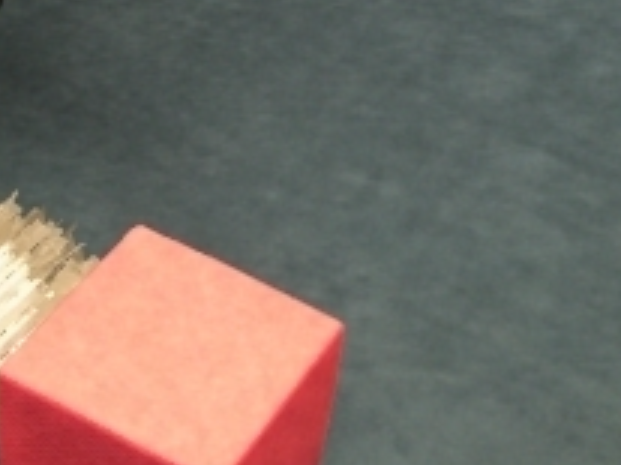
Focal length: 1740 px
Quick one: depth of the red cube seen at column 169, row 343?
47.3 centimetres
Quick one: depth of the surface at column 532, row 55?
70.2 centimetres
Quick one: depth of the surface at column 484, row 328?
58.9 centimetres
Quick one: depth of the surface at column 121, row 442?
45.0 centimetres
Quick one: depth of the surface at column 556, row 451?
55.3 centimetres
